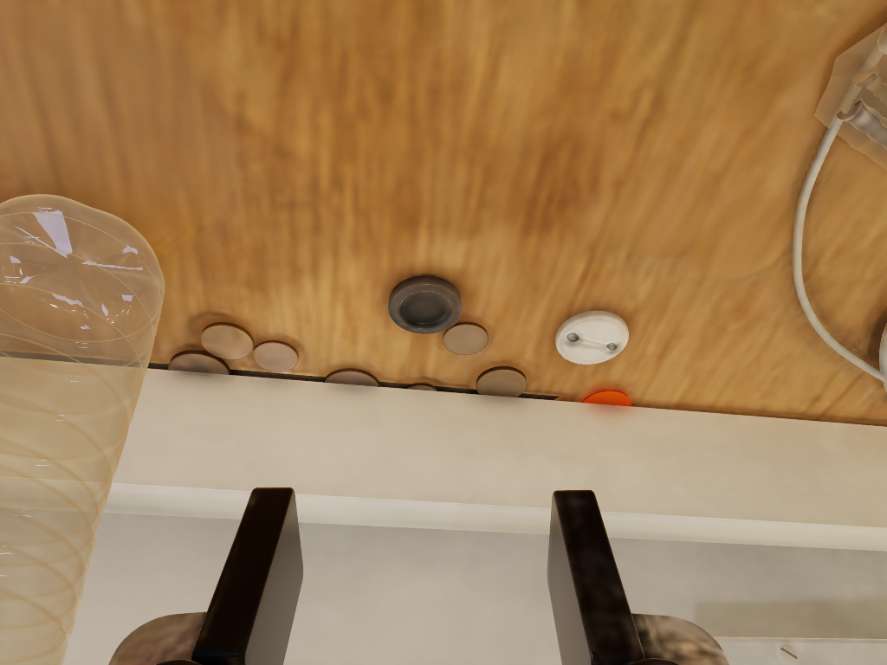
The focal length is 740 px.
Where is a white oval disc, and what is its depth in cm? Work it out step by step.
Position in the image: (605, 333)
Edge pixels: (555, 337), (628, 337)
Size in pixels = 628 − 555 = 73 px
Physical size ≈ 2.8 cm
Depth = focal length × physical size ÷ size in pixels = 740 × 2.8 ÷ 73 = 28.4 cm
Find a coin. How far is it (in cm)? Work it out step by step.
Position in the image: (241, 342)
Edge pixels: (200, 340), (253, 340)
Size in pixels = 253 − 200 = 53 px
Physical size ≈ 2.0 cm
Depth = focal length × physical size ÷ size in pixels = 740 × 2.0 ÷ 53 = 27.9 cm
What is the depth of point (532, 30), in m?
0.200
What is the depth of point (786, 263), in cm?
26.5
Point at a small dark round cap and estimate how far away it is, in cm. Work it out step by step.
Position in the image: (422, 300)
Edge pixels: (388, 304), (462, 304)
Size in pixels = 462 − 388 = 74 px
Physical size ≈ 2.7 cm
Depth = focal length × physical size ÷ size in pixels = 740 × 2.7 ÷ 74 = 27.0 cm
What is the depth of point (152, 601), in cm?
25.6
